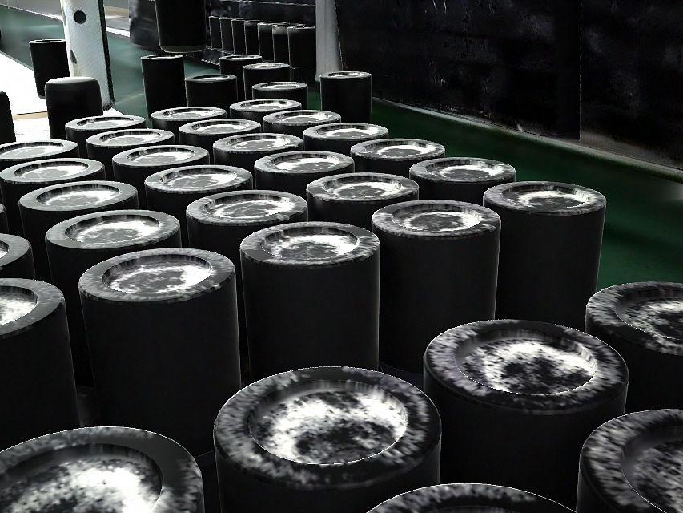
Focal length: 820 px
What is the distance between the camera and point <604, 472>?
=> Roughly 19.6 cm
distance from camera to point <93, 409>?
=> Roughly 36.0 cm
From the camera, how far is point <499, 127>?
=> Roughly 108.8 cm
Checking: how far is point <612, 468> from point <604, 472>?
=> Roughly 0.3 cm
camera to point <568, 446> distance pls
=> Roughly 22.8 cm
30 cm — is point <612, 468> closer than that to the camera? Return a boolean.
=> True
